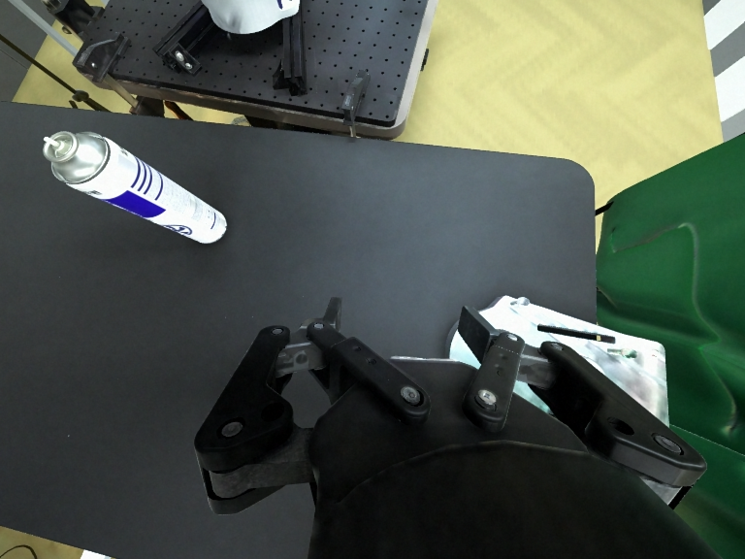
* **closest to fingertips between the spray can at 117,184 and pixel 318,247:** Pixel 318,247
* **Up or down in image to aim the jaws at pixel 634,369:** Down
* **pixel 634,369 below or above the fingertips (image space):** Below
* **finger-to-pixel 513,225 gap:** 297 mm
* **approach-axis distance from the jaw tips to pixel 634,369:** 70 mm
